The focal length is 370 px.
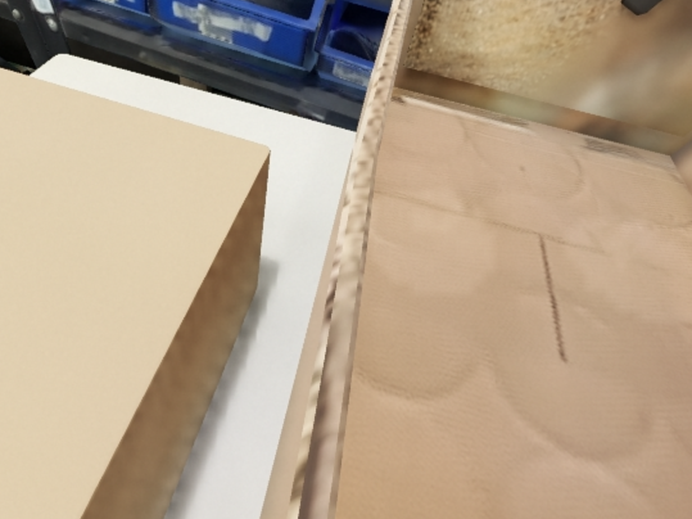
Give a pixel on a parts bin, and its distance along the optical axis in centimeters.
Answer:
[348, 71], 46.7 centimeters

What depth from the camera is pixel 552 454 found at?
185 millimetres

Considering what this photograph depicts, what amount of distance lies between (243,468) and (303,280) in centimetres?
13.9

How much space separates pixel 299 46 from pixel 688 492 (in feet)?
1.542

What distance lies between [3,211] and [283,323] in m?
0.187

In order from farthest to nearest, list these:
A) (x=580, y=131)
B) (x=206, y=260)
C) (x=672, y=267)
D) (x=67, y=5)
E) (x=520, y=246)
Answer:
(x=67, y=5) → (x=580, y=131) → (x=672, y=267) → (x=520, y=246) → (x=206, y=260)

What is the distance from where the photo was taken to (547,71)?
0.308m

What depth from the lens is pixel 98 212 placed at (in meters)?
0.135

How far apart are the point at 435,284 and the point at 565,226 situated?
0.115m

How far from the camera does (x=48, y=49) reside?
0.485 metres

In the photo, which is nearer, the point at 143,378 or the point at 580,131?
the point at 143,378

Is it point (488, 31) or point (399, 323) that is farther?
point (488, 31)

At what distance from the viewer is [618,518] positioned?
0.177m

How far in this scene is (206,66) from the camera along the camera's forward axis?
46.7 cm

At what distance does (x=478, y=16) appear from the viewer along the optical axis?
28.1 centimetres

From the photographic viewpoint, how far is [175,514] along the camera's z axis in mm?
198

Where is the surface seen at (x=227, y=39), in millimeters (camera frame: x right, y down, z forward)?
(-148, -270, 434)

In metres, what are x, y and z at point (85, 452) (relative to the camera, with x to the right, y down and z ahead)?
(-0.072, 0.053, 0.094)
